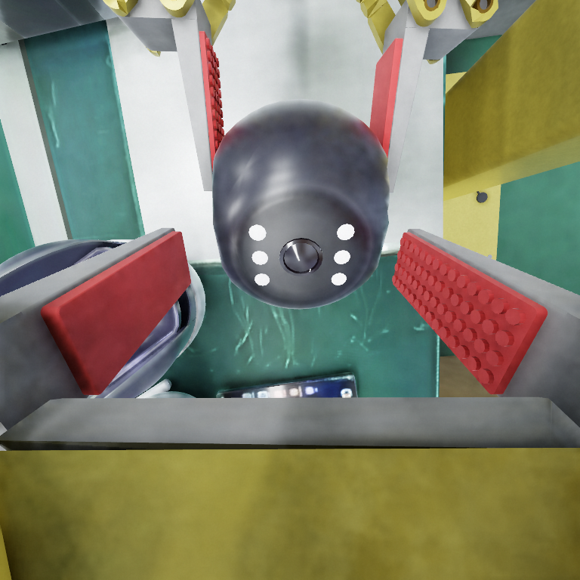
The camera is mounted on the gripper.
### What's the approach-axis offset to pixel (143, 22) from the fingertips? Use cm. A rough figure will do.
3

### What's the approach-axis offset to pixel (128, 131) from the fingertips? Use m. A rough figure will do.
0.20

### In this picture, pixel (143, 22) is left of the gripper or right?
left

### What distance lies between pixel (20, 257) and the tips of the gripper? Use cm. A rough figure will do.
14

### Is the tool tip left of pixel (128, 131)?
No.

